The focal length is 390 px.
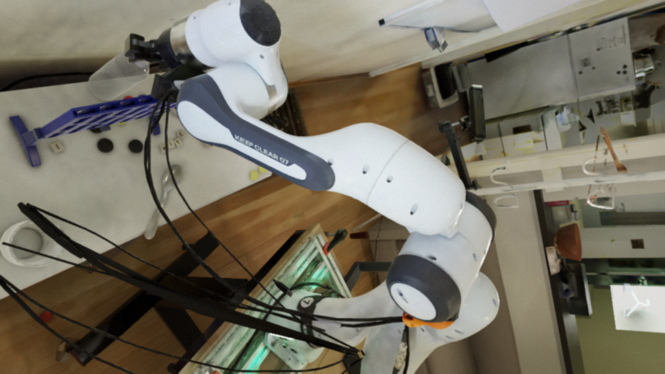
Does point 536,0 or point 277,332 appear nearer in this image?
point 277,332

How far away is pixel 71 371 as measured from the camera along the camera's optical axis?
1.291m

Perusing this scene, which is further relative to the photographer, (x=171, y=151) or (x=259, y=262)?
(x=259, y=262)

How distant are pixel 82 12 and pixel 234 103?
0.346 m

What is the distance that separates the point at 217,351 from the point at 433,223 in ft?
2.155

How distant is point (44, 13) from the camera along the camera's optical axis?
1.995 ft

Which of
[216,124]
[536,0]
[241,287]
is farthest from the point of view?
[536,0]

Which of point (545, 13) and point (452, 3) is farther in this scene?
point (545, 13)

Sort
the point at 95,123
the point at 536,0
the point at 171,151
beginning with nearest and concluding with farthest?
the point at 95,123
the point at 171,151
the point at 536,0

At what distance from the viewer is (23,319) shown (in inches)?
47.47

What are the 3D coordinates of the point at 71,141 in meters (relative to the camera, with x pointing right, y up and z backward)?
(-0.549, 0.095, -0.814)

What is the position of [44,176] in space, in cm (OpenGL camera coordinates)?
(-57.4, 2.1, -77.0)

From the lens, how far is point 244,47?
0.535 meters

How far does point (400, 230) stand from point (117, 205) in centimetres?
177.4

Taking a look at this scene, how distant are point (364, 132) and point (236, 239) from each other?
4.839ft

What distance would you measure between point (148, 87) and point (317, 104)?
157.8 centimetres

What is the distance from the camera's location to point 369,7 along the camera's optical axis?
109.5 cm

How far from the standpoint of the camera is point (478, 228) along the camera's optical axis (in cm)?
55.5

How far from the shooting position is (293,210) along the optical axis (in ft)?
7.202

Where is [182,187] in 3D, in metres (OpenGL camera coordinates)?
(-0.388, -0.001, -1.002)

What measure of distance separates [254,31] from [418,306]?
0.427 metres

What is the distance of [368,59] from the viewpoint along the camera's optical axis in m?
2.203

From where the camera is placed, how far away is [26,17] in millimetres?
607
